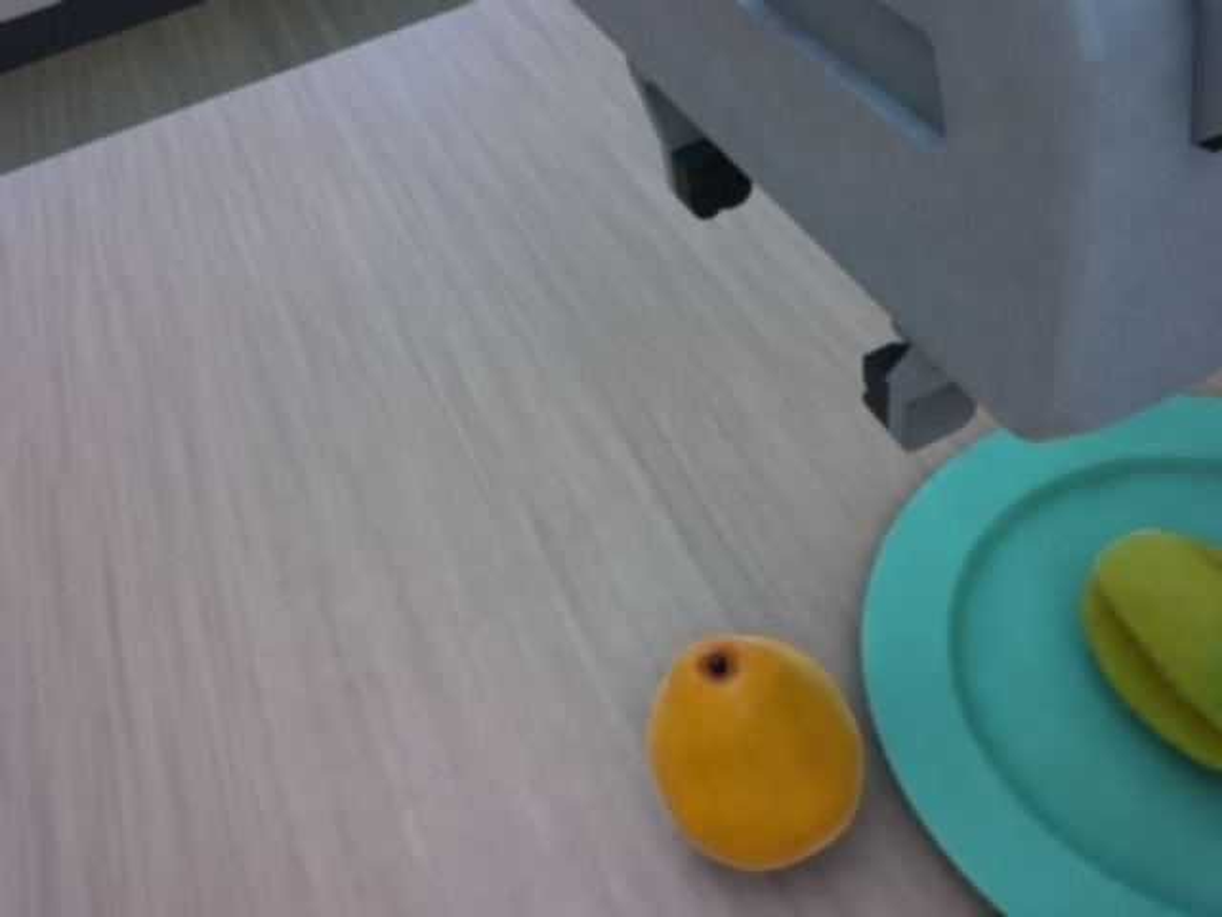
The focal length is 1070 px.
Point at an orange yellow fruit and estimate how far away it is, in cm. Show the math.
Pixel: (716, 767)
Opposite edges: (699, 641), (806, 855)
Apparent size = √((806 - 699)² + (855 - 641)²) = 239 px
True size ≈ 7.5 cm
Distance from the camera = focal length · true size / apparent size = 1070 · 7.5 / 239 = 33.6 cm
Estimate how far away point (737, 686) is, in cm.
31.9
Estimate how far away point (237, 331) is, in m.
0.596
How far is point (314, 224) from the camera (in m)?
0.651
